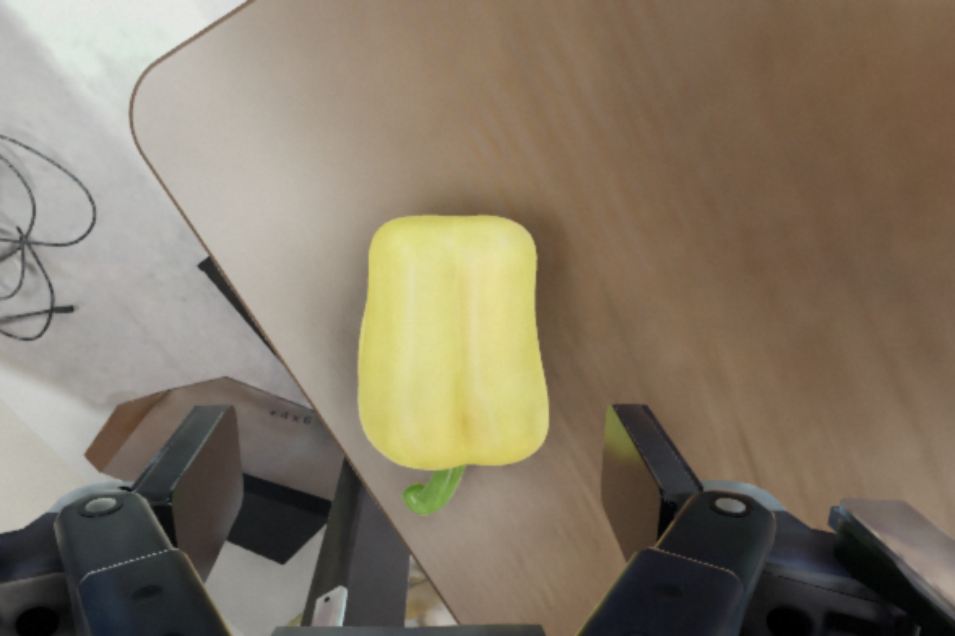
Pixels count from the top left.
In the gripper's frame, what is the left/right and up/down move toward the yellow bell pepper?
right by 0.5 centimeters; up by 1.2 centimeters

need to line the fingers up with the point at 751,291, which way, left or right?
right

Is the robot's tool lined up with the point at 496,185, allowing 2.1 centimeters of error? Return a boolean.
false

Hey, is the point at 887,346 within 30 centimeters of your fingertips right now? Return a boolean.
true

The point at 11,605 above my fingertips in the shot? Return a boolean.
false

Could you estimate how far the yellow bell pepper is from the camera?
approximately 16.6 centimeters

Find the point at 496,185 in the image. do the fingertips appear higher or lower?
lower

